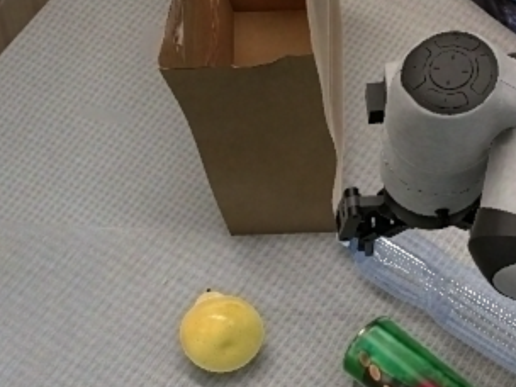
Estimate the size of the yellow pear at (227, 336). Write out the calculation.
Actual size ≈ 7.5 cm
Edges: (185, 315), (257, 351)
Apparent size = √((257 - 185)² + (351 - 315)²) = 80 px
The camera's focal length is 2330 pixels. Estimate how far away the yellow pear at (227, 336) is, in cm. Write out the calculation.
Depth = focal length · actual size / apparent size = 2330 · 7.5 / 80 = 218.4 cm
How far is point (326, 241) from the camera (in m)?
2.260
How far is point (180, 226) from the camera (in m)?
2.272
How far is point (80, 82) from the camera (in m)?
2.378
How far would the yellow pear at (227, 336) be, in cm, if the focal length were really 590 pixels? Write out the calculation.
Depth = focal length · actual size / apparent size = 590 · 7.5 / 80 = 55.3 cm
